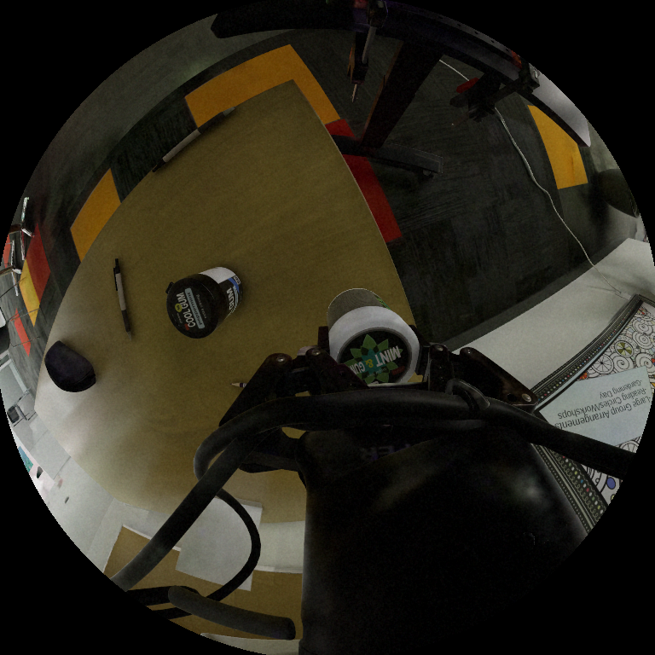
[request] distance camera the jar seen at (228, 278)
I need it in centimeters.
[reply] About 23.7 centimetres.
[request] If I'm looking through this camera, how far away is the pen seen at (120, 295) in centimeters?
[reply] About 25.8 centimetres.
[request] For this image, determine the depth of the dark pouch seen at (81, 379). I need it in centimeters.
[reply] About 28.7 centimetres.
